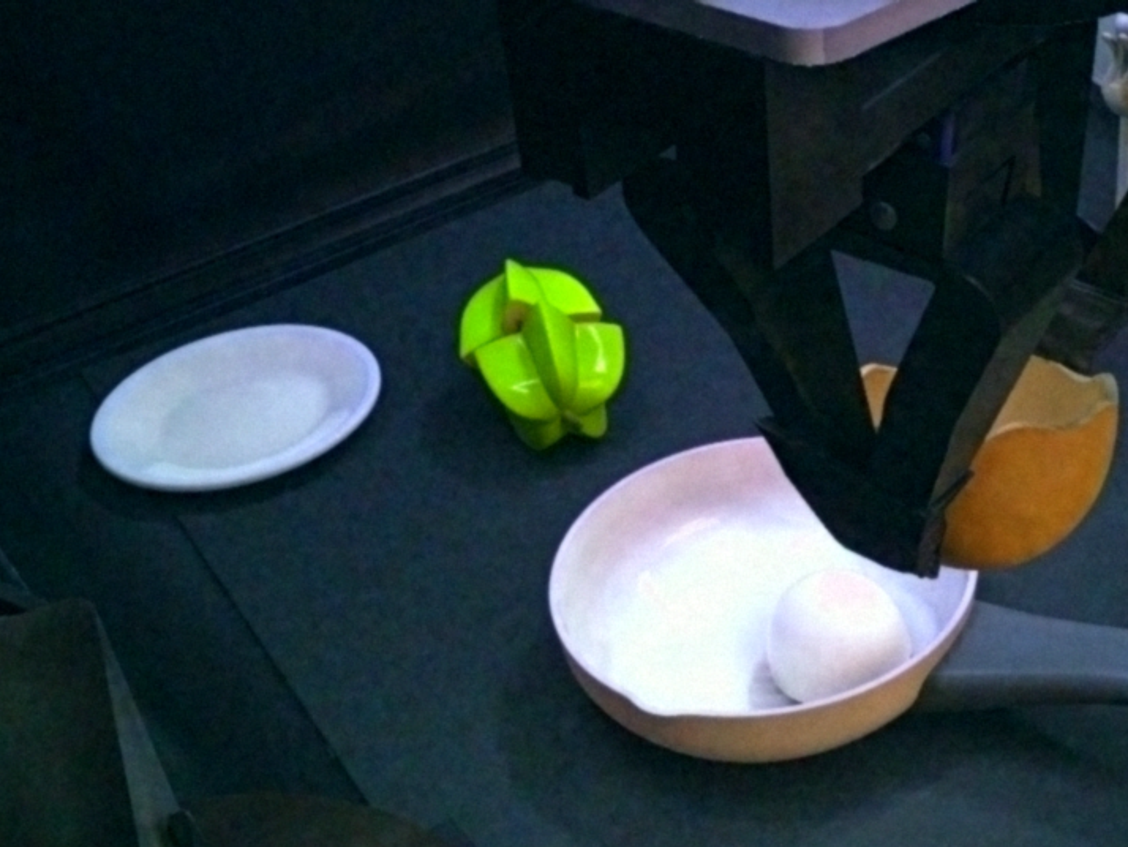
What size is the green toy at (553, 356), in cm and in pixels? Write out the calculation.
True span ~ 4.7 cm
Edge pixels: (528, 313), (601, 434)
Span in the image = sqrt((601 - 528)**2 + (434 - 313)**2) = 141 px
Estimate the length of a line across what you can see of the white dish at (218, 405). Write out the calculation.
True span ~ 10.0 cm
Edge pixels: (91, 449), (379, 367)
Span in the image = sqrt((379 - 91)**2 + (449 - 367)**2) = 299 px
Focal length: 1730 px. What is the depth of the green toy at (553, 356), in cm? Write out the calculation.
Depth = focal length * true span / span in the image = 1730 * 4.7 / 141 = 57.7 cm
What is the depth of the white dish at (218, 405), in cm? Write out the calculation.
Depth = focal length * true span / span in the image = 1730 * 10.0 / 299 = 57.9 cm
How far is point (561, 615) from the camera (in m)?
0.46
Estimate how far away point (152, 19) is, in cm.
63.2
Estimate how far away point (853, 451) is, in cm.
24.9
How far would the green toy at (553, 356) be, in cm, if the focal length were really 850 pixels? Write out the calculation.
Depth = focal length * true span / span in the image = 850 * 4.7 / 141 = 28.3 cm
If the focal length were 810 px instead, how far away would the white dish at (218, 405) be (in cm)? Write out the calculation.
Depth = focal length * true span / span in the image = 810 * 10.0 / 299 = 27.1 cm
